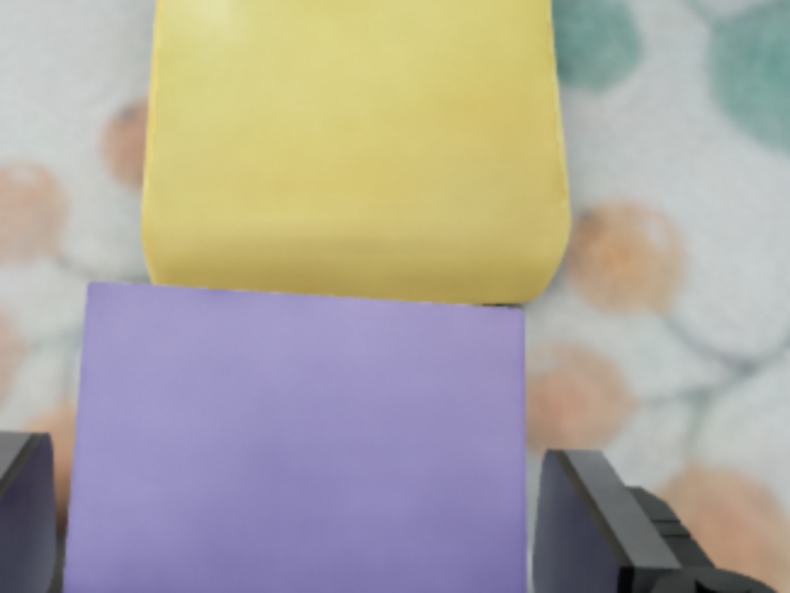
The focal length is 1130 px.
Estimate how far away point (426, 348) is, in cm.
13.4
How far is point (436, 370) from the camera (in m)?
0.133
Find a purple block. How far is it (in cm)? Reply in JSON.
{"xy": [387, 521], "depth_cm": 12.8}
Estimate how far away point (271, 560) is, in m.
0.126
